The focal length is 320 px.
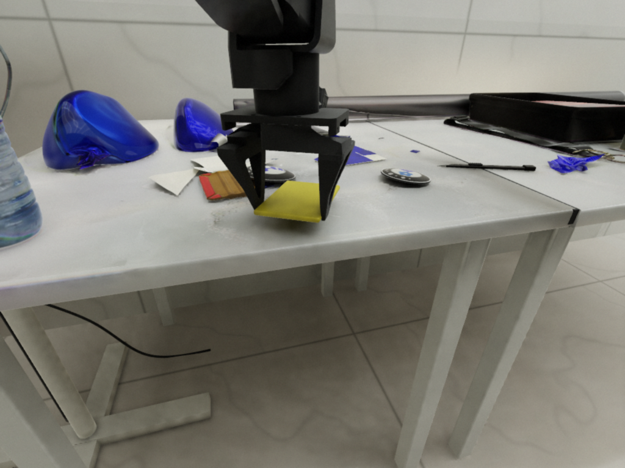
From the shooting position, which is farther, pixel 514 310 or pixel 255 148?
pixel 514 310

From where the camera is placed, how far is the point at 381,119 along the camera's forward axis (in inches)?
36.92

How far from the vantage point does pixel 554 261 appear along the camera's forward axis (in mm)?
509

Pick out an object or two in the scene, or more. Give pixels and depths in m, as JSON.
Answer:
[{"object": "black strap", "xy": [484, 129], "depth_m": 0.782}, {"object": "white triangular paper", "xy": [171, 184], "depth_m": 0.446}, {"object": "glossy blue rounded shell", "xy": [75, 136], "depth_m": 0.471}, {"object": "yellow rectangular block", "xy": [307, 197], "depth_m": 0.352}]

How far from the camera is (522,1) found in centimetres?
106.2

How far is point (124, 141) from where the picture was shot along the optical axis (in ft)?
1.763

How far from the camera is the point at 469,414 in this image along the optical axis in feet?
2.373

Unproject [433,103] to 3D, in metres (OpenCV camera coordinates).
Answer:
(0.358, -0.387, 0.941)

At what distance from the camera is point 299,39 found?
0.244 meters

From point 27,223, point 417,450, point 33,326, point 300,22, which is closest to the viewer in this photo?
point 300,22

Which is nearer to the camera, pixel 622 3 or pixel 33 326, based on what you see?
pixel 33 326

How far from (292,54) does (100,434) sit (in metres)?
1.006

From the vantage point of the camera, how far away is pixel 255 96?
265 mm

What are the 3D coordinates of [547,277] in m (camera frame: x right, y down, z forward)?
(0.391, 0.073, 0.526)

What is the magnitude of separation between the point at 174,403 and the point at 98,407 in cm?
20.4

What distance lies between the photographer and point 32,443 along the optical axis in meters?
0.403

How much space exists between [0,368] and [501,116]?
1.093m

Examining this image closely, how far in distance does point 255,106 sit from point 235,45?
4.7 cm
